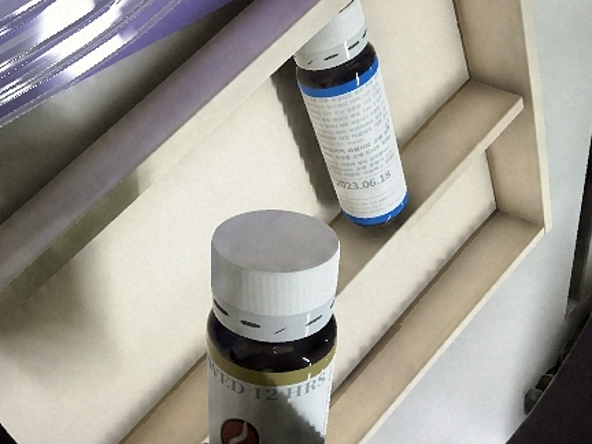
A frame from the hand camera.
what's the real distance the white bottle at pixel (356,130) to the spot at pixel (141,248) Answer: roughly 7.2 cm
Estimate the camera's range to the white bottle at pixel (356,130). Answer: roughly 16.0 cm
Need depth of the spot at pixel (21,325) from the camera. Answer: roughly 14.1 cm
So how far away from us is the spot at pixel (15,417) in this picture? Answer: roughly 15.1 cm
